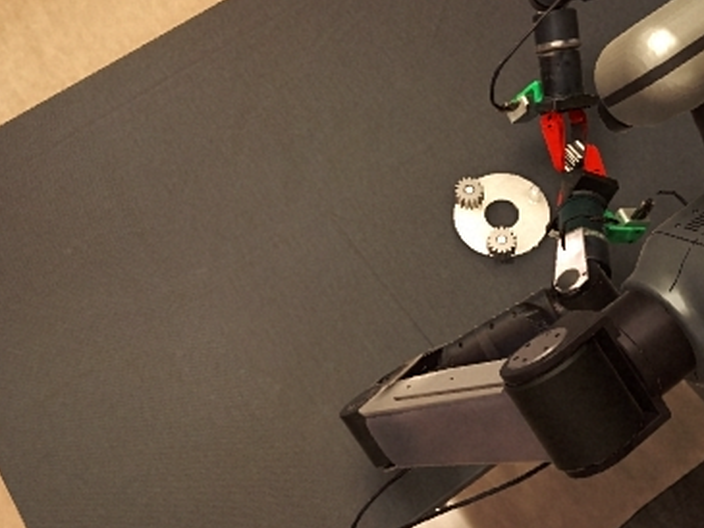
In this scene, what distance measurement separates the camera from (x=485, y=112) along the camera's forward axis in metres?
1.494

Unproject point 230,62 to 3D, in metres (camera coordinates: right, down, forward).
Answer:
(-0.195, -0.326, 1.593)

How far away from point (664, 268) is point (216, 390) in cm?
70.8

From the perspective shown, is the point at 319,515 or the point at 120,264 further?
the point at 120,264

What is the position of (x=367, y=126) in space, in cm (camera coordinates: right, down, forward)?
(2.4, -21.3, 150.8)

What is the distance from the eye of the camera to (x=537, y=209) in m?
1.401

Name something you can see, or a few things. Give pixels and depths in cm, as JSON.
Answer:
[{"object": "silver carrier plate", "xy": [539, 218], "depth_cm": 139.4}]

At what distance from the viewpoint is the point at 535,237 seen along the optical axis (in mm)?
1381

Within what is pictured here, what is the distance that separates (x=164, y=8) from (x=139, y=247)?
1575 mm

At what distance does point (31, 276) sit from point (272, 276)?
0.354 meters

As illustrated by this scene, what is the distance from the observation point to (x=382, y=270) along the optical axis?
4.581 ft

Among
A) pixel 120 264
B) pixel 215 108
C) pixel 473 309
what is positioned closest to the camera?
pixel 473 309

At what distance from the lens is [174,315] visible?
1.405 meters

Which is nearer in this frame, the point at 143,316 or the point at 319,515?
the point at 319,515

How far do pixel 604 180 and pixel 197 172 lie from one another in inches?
24.89

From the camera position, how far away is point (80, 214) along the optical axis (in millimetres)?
1498

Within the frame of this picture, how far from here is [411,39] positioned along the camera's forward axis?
1.572 metres

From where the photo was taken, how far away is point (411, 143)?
1.485 m
